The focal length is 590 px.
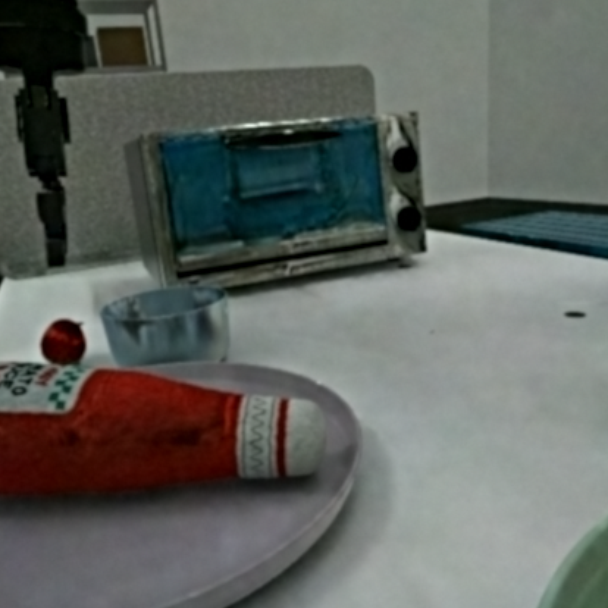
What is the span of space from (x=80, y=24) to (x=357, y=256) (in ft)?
1.482

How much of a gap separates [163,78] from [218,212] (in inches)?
17.26

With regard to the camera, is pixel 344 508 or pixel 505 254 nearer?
pixel 344 508

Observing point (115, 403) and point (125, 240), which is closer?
point (115, 403)

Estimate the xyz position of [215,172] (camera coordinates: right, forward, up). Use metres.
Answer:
(-0.109, 0.723, 0.161)

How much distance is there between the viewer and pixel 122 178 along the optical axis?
1.043m

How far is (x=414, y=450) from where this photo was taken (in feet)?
1.129

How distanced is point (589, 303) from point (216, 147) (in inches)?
17.92

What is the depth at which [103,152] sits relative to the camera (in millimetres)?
1021

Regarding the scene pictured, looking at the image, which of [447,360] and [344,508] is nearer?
[344,508]

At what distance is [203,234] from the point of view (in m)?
0.728

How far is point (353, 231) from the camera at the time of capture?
80.0 cm

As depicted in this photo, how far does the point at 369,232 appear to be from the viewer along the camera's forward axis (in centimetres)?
80.9

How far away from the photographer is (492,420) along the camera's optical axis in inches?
14.60

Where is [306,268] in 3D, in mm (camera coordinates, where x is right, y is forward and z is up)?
(3, 785, 48)

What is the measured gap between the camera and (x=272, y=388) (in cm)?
42.9

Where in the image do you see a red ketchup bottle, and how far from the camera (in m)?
(43, 429), 0.290 m

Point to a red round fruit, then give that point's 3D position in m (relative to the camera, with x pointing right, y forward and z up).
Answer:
[66,335], at (-0.214, 0.527, -0.029)

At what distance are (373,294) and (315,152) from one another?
208 millimetres
